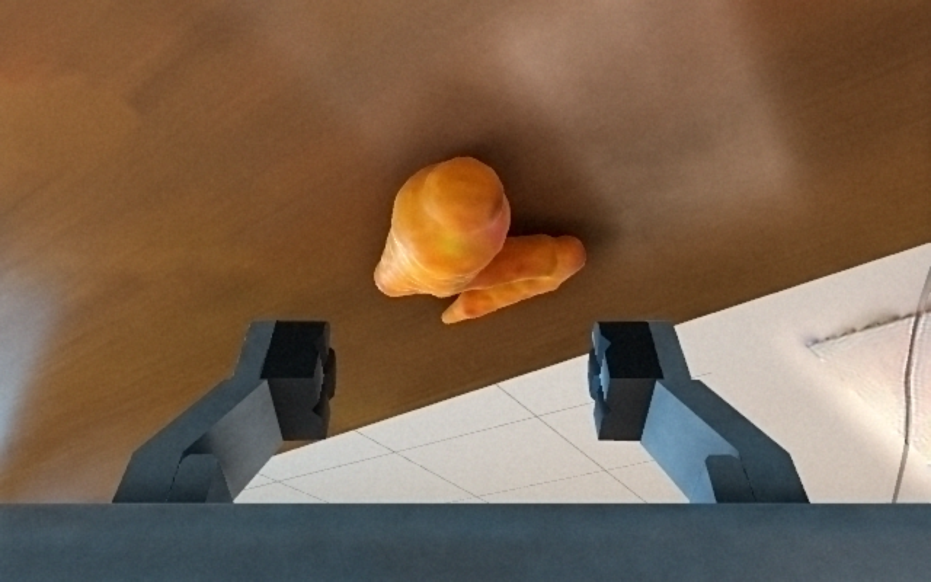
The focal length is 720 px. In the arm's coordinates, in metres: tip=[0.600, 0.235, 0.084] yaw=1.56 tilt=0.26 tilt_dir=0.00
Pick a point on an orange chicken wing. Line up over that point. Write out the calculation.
Orange chicken wing: at (451, 246)
Where the gripper would land: (462, 250)
Error right in the image ≈ -0.003 m
Error up in the image ≈ 0.001 m
Image right, in the arm's axes = (cos(yaw), sin(yaw)) = (cos(1.56), sin(1.56)) = (0.011, 1.000)
Image up, in the arm's axes = (-sin(yaw), cos(yaw)) = (-1.000, 0.011)
Move = error right × image right + error up × image up = -0.003 × (0.011, 1.000) + 0.001 × (-1.000, 0.011) = (-0.001, -0.003) m
New position = tip + move = (0.600, 0.235) + (-0.001, -0.003) = (0.599, 0.232) m
Distance to move = √((-0.001)² + (-0.003)²) = 0.003 m
Lined up before moving (within 0.02 m)? 0.003 < 0.02, so yes
